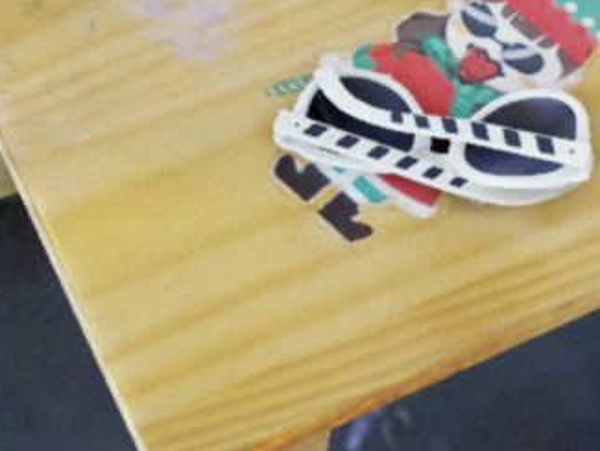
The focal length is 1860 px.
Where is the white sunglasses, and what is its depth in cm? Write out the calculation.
Location: (383, 115)
Opposite edges: (277, 119), (592, 154)
Size in pixels = √((592 − 277)² + (154 − 119)²) = 317 px
True size ≈ 12.3 cm
Distance = focal length × true size / size in pixels = 1860 × 12.3 / 317 = 72.2 cm
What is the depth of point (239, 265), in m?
0.70
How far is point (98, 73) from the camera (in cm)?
73.3
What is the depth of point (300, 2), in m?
0.76
